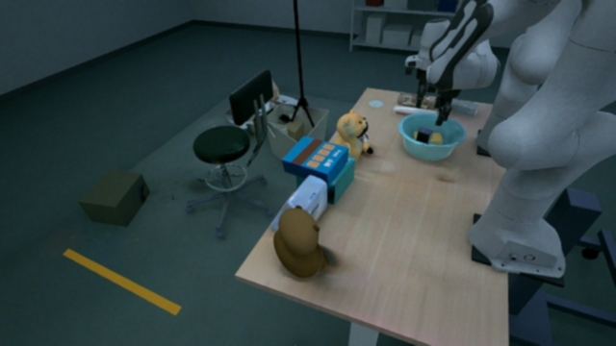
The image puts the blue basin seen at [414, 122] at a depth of 124 cm.
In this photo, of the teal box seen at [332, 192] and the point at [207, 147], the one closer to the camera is the teal box seen at [332, 192].
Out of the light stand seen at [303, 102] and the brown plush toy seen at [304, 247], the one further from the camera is the light stand.
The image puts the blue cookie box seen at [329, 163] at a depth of 94 cm.
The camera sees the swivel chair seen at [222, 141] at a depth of 165 cm.
